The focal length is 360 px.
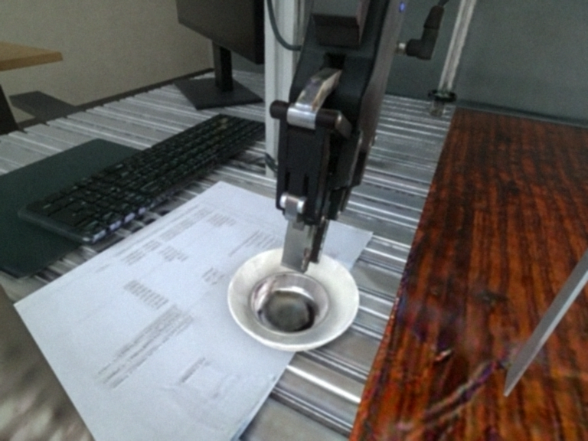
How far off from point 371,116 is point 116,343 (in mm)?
243

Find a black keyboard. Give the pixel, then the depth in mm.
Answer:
(96, 213), 375 mm

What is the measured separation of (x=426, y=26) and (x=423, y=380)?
0.25 metres

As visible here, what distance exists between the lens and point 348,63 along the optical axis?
213 millimetres

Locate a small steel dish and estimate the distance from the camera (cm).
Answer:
[306, 304], 29.3 cm

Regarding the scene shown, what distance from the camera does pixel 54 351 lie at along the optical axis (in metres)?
0.26

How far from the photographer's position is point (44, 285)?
0.31m

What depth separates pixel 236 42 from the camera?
601 millimetres

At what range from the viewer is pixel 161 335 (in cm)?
27.0

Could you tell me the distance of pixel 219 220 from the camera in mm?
396

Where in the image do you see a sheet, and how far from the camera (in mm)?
(258, 405), 230 mm

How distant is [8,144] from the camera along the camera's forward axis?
1.862 ft

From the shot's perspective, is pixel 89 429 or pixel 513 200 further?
pixel 513 200

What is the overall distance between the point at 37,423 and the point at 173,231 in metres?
0.34

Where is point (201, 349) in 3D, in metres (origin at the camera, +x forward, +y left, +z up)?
(0.262, 0.067, -0.094)

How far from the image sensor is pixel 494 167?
0.54 m

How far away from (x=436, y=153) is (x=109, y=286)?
50.2cm

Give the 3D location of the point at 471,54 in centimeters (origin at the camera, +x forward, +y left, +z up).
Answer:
(76.5, -37.8, 35.4)

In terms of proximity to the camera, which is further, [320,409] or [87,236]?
[87,236]

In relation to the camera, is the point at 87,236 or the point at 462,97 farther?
the point at 462,97
